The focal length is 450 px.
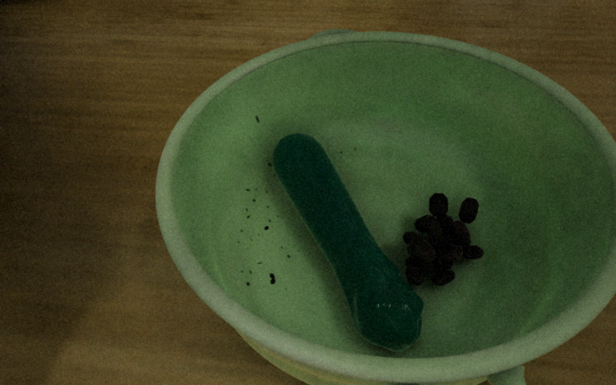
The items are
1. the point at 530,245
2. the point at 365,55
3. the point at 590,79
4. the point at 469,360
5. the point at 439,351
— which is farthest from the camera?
the point at 590,79

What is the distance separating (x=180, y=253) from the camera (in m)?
0.130

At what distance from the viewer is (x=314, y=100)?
0.219m

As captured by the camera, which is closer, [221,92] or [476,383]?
[476,383]

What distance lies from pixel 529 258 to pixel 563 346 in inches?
1.30

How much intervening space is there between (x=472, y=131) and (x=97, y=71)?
23.8 centimetres

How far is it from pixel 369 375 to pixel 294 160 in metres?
0.106

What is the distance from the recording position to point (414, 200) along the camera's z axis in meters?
0.207

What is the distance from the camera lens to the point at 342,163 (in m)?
0.226

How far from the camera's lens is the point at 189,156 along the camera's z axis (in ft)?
0.570

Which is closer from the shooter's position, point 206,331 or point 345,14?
point 206,331

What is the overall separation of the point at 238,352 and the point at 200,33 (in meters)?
0.237

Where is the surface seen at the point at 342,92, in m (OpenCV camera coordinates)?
(0.017, -0.049, 0.220)

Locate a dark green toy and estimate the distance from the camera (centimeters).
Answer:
(318, 201), 18.0 centimeters

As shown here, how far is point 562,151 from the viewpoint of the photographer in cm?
17.2

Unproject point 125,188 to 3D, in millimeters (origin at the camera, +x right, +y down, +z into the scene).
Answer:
(-91, -2, 226)

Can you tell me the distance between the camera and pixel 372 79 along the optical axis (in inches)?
8.56

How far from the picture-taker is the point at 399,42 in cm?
20.3
